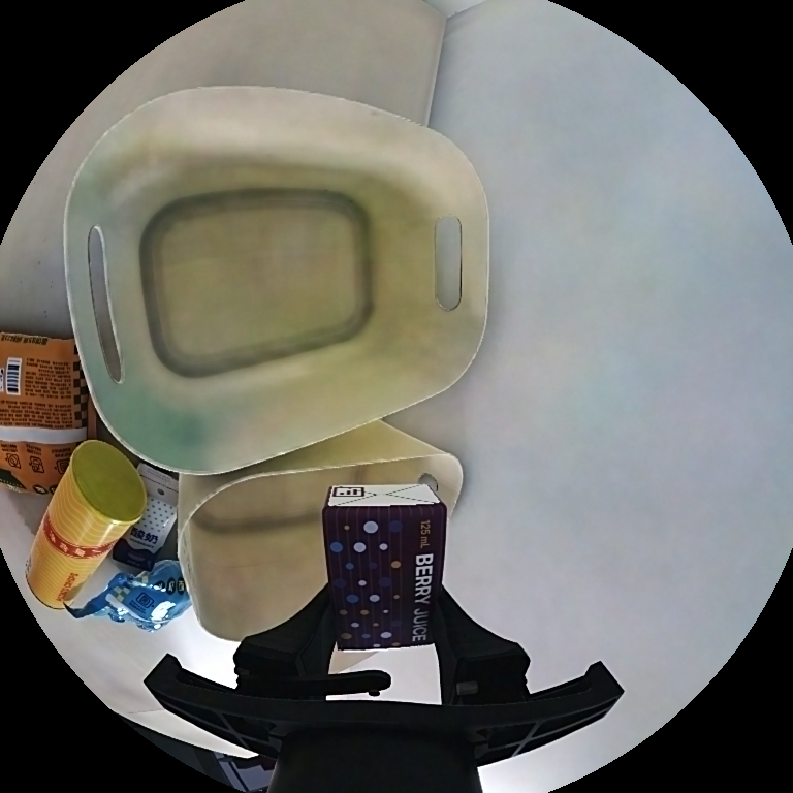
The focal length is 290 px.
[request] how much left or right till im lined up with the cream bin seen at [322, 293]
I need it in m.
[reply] 0.065m left.
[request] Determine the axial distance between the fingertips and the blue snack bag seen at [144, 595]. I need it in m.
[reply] 0.017m.
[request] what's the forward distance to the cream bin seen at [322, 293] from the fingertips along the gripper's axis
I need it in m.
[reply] 0.138m.
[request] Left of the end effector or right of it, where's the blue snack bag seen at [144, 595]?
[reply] Left.
